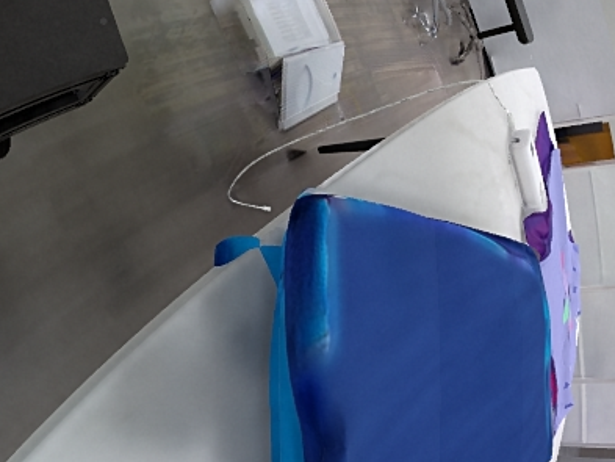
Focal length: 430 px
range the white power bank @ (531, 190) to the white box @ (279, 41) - 0.89m
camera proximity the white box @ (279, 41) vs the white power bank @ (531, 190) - the white power bank
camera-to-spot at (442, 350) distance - 0.23m
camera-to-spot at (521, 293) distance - 0.33m
